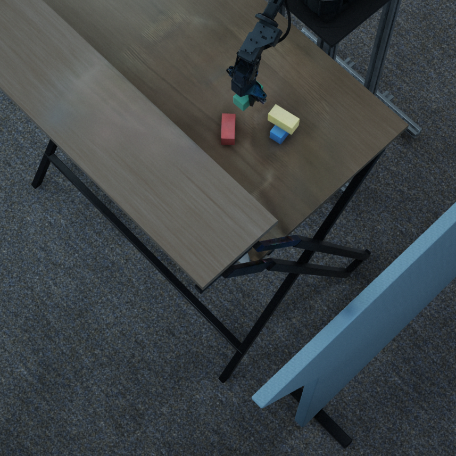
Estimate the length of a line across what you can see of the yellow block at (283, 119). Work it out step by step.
Physical size ≈ 6.6 cm
Endpoints: (270, 111), (296, 127)
Size in pixels = √((296 − 270)² + (127 − 111)²) = 31 px
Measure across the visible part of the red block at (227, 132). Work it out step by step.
Physical size ≈ 6.6 cm
Endpoints: (227, 144), (228, 113)
Size in pixels = √((228 − 227)² + (144 − 113)²) = 31 px
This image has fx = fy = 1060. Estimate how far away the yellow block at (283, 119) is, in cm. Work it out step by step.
Distance = focal length × physical size / size in pixels = 1060 × 6.6 / 31 = 225.7 cm
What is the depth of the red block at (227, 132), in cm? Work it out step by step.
Distance = focal length × physical size / size in pixels = 1060 × 6.6 / 31 = 225.7 cm
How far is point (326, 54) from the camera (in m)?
2.37
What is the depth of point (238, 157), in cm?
226.2
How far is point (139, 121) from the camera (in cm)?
214.5
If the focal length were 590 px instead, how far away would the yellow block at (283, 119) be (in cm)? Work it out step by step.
Distance = focal length × physical size / size in pixels = 590 × 6.6 / 31 = 125.6 cm
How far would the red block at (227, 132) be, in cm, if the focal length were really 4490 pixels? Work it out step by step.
Distance = focal length × physical size / size in pixels = 4490 × 6.6 / 31 = 955.9 cm
